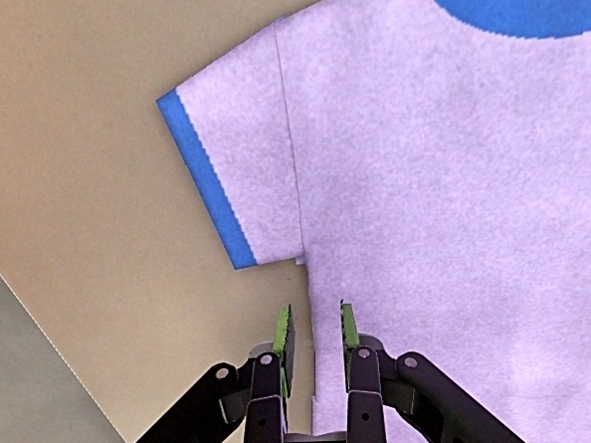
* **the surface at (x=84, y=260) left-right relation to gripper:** Left.
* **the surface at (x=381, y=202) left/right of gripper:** Right.
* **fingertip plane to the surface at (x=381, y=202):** 1.8 centimetres.
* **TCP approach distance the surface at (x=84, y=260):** 2.1 centimetres.
